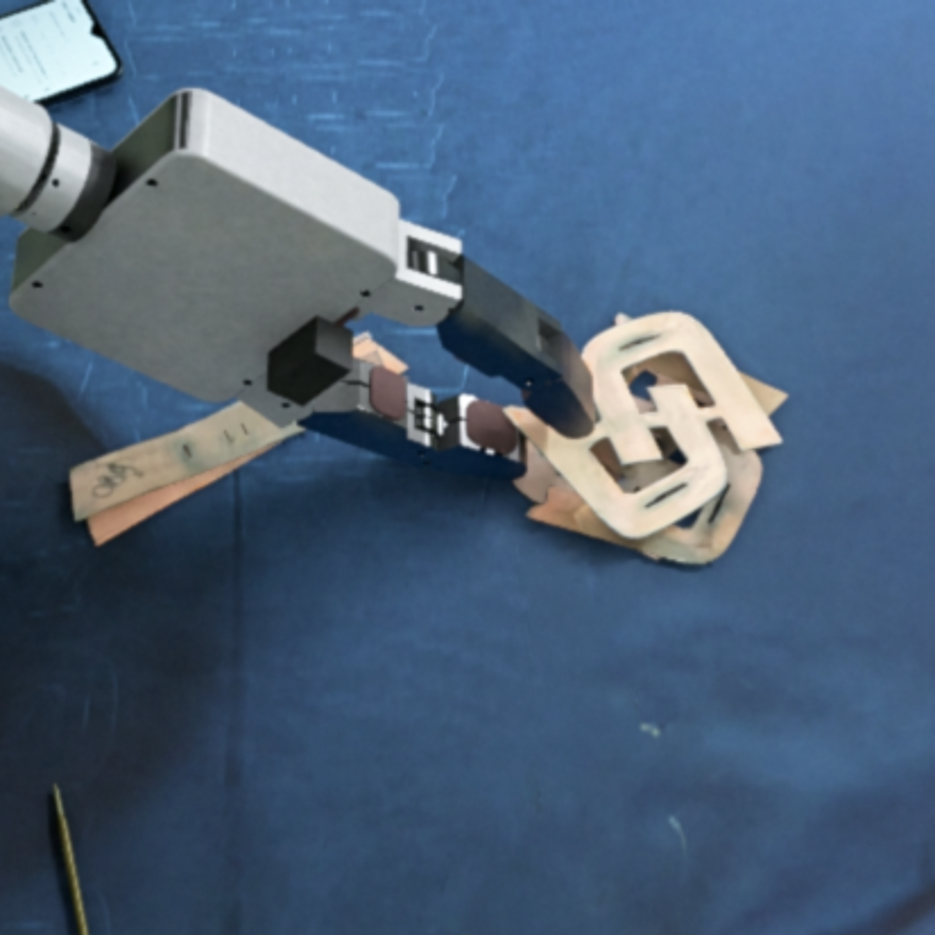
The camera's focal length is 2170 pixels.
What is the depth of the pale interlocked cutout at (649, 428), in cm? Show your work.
Actual size ≈ 11.3 cm
Endpoints: (585, 346), (707, 502)
Size in pixels = √((707 - 585)² + (502 - 346)²) = 198 px
Depth = focal length × actual size / size in pixels = 2170 × 11.3 / 198 = 123.8 cm
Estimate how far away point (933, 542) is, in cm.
118.9
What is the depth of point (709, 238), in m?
1.28
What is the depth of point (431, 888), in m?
1.08
